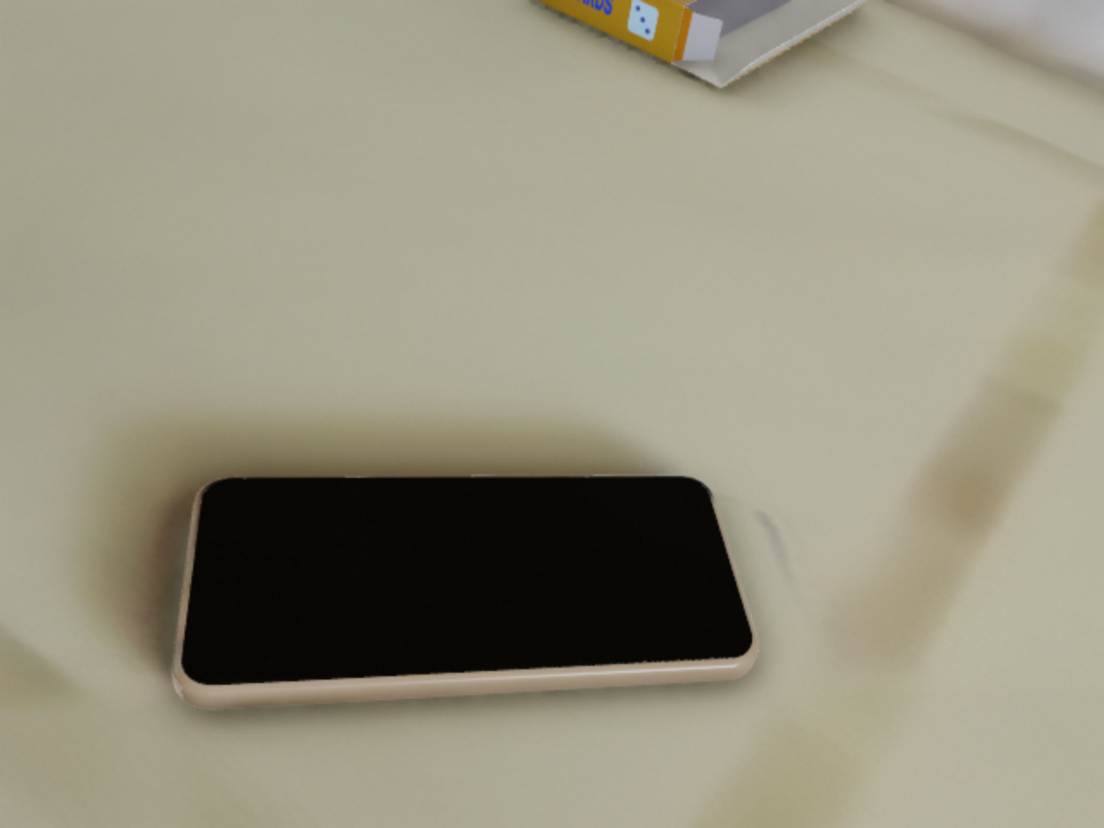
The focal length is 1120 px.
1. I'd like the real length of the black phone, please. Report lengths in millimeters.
165 mm
